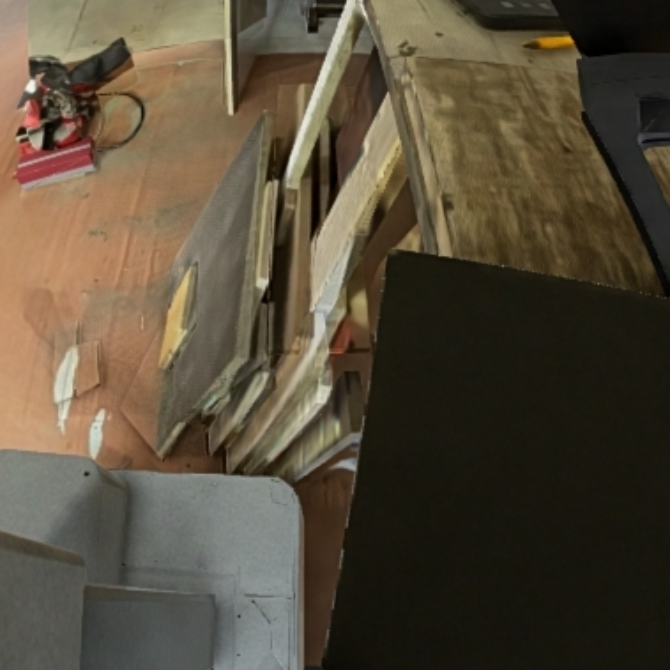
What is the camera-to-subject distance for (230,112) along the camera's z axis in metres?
1.549

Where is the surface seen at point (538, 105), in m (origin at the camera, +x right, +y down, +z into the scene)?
(0.100, -0.112, 0.222)

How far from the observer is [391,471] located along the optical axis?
0.107 metres

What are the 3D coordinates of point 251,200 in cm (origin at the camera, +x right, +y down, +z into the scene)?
(-12.1, -19.7, 73.3)

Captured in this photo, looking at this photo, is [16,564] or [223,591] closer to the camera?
[16,564]

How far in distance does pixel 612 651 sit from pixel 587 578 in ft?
0.061

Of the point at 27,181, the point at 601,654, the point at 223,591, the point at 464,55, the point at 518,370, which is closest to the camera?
the point at 601,654

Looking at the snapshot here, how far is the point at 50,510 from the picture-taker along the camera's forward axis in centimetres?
57.5

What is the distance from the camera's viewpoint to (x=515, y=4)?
292mm

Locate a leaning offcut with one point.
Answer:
(262,423)

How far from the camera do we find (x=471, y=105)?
219 millimetres

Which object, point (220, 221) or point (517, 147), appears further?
point (220, 221)

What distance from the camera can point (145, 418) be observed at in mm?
1052

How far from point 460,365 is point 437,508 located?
0.034 meters

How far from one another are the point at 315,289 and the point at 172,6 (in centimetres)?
117.7

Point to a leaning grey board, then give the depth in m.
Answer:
(214, 342), 0.789 m

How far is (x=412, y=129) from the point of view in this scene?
0.766 feet

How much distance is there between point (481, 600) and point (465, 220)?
0.133m

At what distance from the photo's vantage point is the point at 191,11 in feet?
4.021
